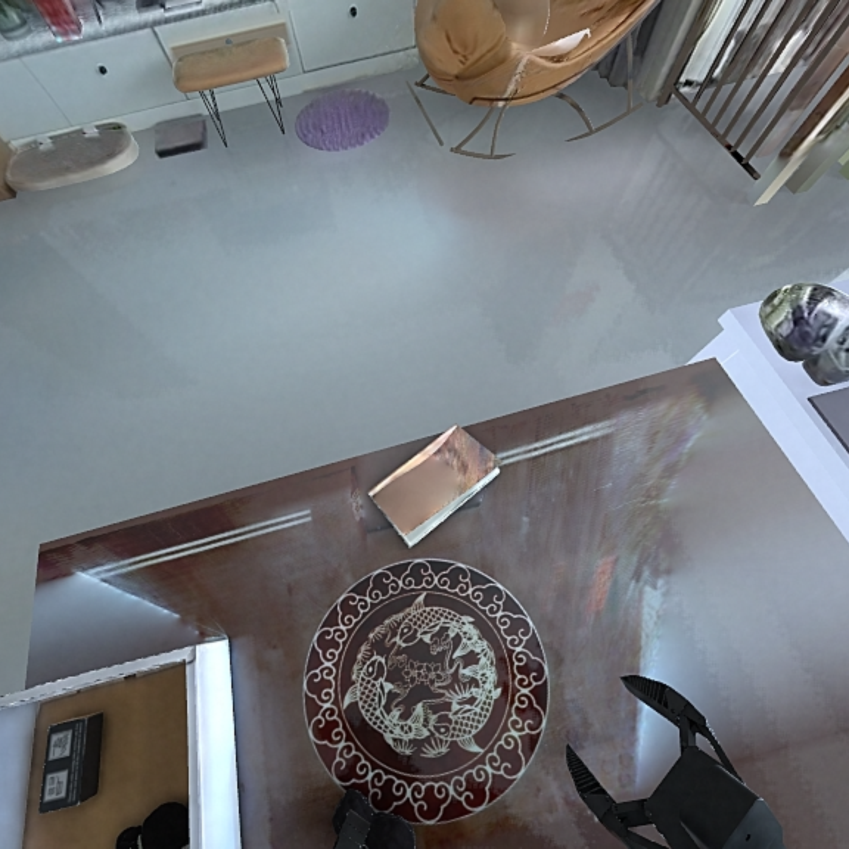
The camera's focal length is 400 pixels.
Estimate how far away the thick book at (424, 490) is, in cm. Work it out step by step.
Actual size ~ 21.6 cm
Opposite edges: (388, 520), (482, 445)
Size in the image = sqrt((482 - 388)**2 + (520 - 445)**2) = 120 px
Distance = focal length * actual size / size in the image = 400 * 21.6 / 120 = 72.0 cm
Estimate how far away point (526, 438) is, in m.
0.775
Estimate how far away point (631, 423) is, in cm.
77.2
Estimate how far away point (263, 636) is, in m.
0.671
